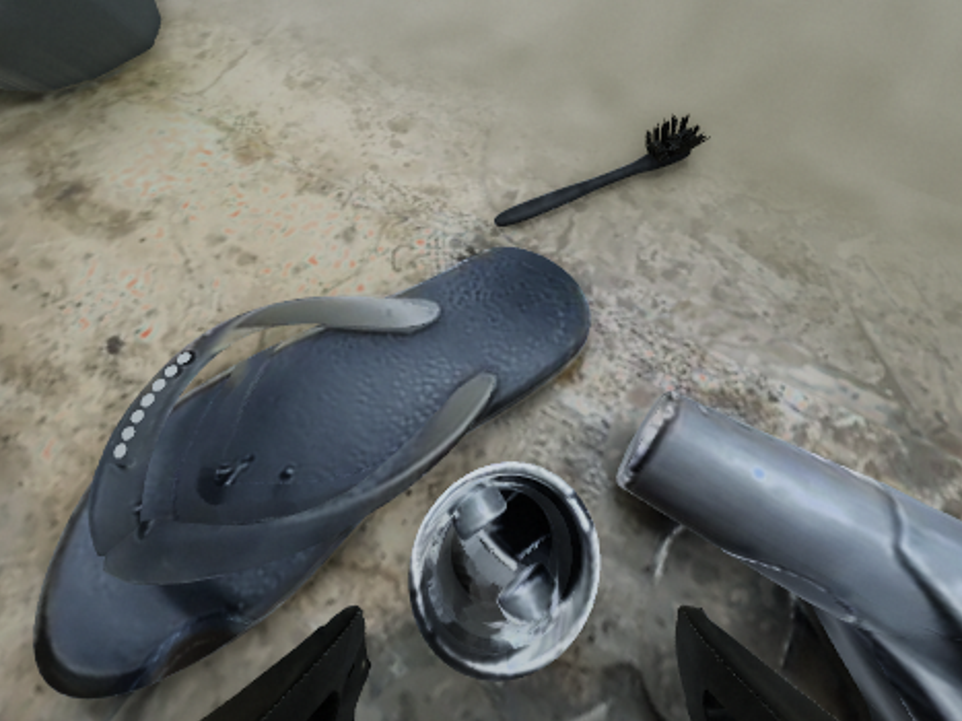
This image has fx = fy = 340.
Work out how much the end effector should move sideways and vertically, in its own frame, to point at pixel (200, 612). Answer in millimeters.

Left: 131 mm, then down: 50 mm.

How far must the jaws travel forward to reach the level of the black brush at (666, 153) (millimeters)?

Roughly 169 mm.

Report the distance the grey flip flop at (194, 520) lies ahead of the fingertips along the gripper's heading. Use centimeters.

Roughly 6.8 cm.

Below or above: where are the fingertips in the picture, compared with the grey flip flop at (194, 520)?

Below.

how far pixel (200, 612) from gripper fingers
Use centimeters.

Roughly 14.9 cm.

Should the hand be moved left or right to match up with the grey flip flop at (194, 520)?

Left.

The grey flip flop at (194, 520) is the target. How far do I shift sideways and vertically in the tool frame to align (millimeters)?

Left: 144 mm, then down: 20 mm.

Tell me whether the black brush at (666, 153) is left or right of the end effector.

Right.

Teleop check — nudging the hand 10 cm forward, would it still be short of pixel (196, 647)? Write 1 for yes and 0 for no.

0

